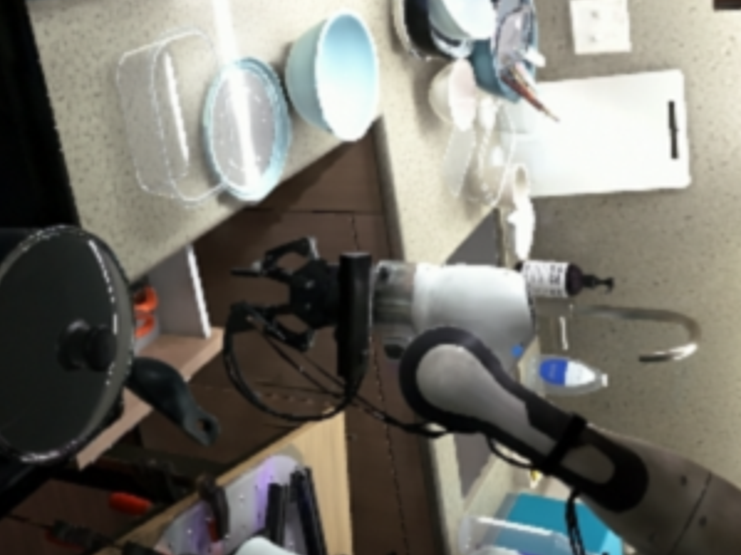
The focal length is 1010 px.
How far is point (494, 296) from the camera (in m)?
1.094
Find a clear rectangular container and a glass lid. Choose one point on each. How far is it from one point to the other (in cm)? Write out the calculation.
Clear rectangular container: at (199, 184), depth ≈ 119.5 cm
Glass lid: at (30, 303), depth ≈ 79.5 cm
Gap across the image ≈ 12.7 cm
Depth gap = 119.5 - 79.5 = 40.0 cm
Distance = √(gap across the image² + depth gap²) = √(12.7² + 40.0²) = 42.0 cm
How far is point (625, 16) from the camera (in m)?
2.048
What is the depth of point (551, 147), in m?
2.147
